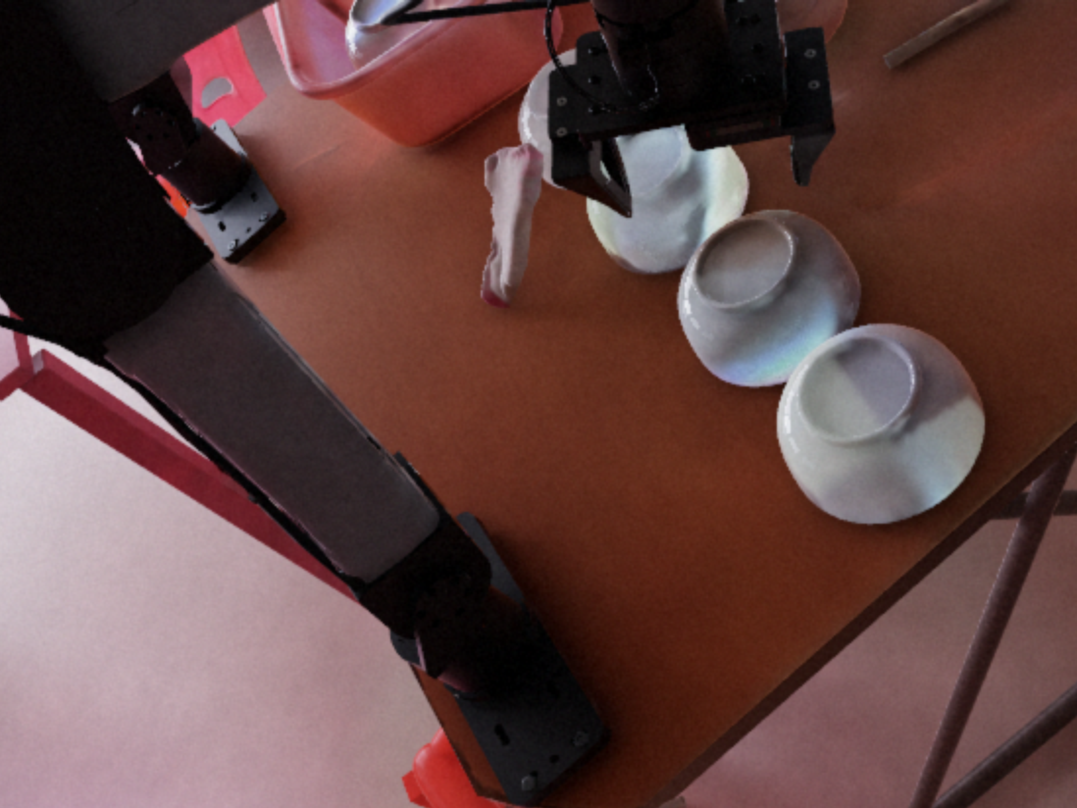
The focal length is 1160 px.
**Question:** 300 mm wide hole, the white bowl at (877, 434) pass or not
Answer yes or no.
**Answer:** yes

**Question:** Give the depth of the bowl at (758, 287) relative to the camera. I need it in millimeters. Leave out the unit.
**Answer:** 698

**Question:** What depth does the camera see the crumpled cloth at (522, 185) at? I need it in millimeters. Leave out the unit.
**Answer:** 777

